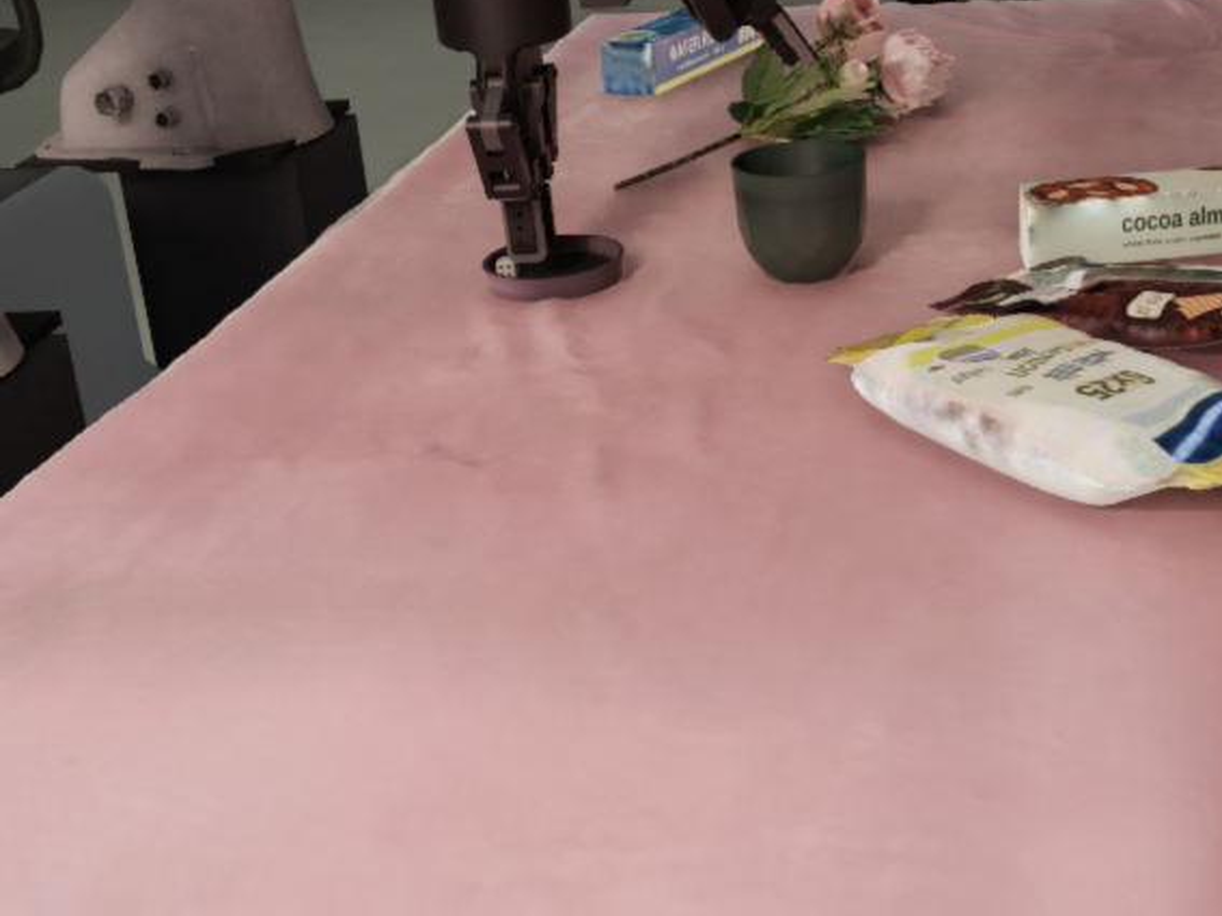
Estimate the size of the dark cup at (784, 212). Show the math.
Physical size: about 7.4 cm
Opposite edges: (737, 215), (868, 209)
Size in pixels = sqrt((868 - 737)^2 + (215 - 209)^2) = 131 px
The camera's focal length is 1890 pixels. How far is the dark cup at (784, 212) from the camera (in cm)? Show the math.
Distance from the camera = focal length * physical size / size in pixels = 1890 * 7.4 / 131 = 106.8 cm
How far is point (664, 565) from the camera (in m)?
0.763
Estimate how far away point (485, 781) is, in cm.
62.9
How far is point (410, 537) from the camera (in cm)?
80.3
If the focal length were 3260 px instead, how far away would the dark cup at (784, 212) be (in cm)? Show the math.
Distance from the camera = focal length * physical size / size in pixels = 3260 * 7.4 / 131 = 184.2 cm
